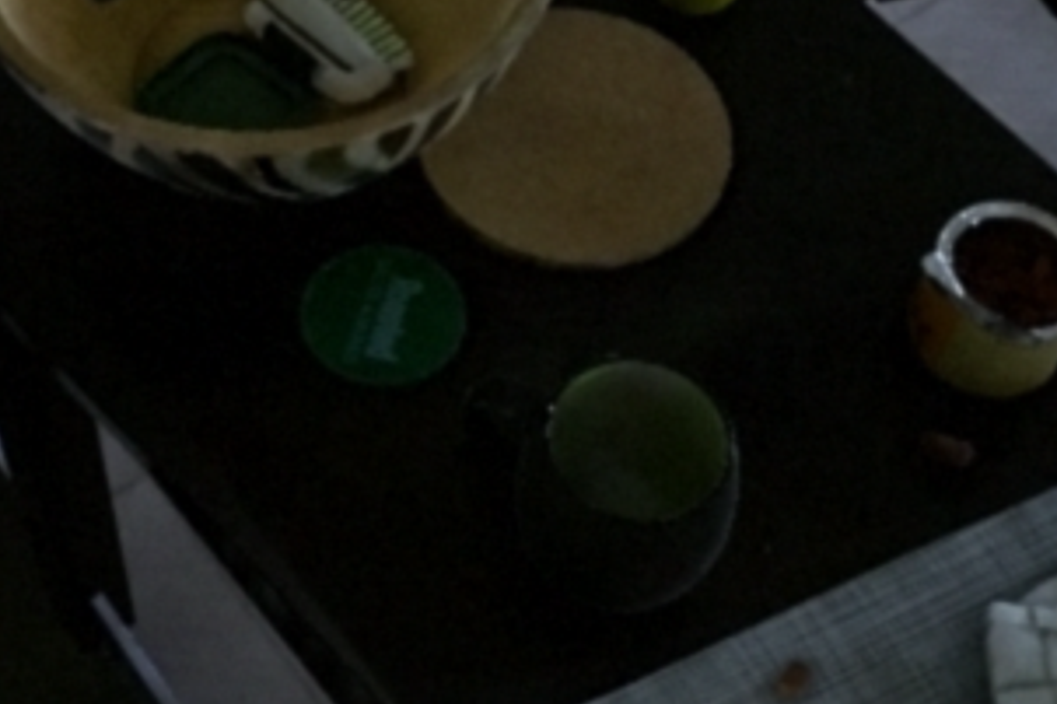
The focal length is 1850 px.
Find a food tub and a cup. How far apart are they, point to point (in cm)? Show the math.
Food tub: at (1009, 355), depth ≈ 94.6 cm
Cup: at (649, 450), depth ≈ 92.0 cm
Gap across the image ≈ 19.2 cm
Depth gap = 94.6 − 92.0 = 2.6 cm
Distance = √(gap across the image² + depth gap²) = √(19.2² + 2.6²) = 19.4 cm
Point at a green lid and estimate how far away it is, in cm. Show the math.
Position in the image: (362, 323)
Edges: (297, 318), (464, 318)
Apparent size = 464 − 297 = 167 px
Actual size ≈ 8.8 cm
Depth = focal length × actual size ÷ apparent size = 1850 × 8.8 ÷ 167 = 97.5 cm
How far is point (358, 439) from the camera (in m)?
0.941
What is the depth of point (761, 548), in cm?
92.2
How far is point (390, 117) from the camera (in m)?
0.871
